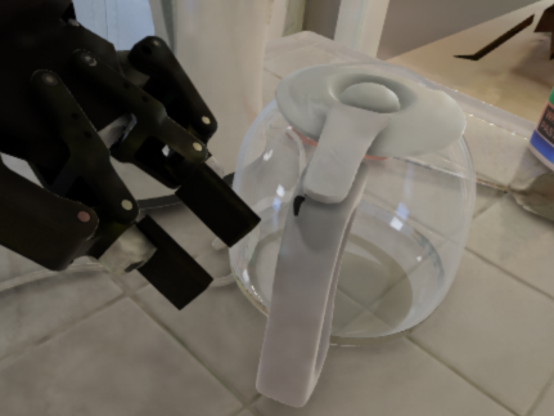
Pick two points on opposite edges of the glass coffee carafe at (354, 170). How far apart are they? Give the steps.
Actual span ≈ 16.8 cm
Edge pixels: (347, 346), (359, 62)
Span in the image = √((359 − 347)² + (346 − 62)²) = 284 px
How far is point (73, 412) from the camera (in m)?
0.30
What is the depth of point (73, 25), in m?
0.25
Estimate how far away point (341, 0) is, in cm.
189.9
